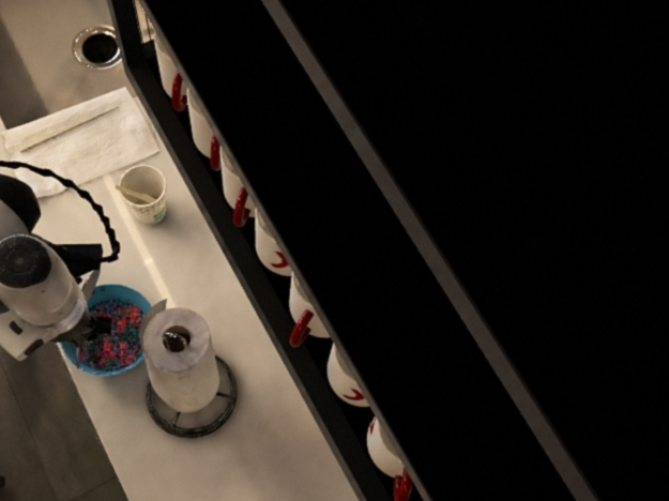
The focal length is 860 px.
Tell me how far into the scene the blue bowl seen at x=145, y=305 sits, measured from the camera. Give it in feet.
Close to 5.3 feet.

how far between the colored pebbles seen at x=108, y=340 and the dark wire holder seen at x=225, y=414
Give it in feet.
About 0.9 feet, straight-line.

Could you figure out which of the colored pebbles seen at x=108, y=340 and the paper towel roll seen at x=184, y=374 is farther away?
Probably the colored pebbles.

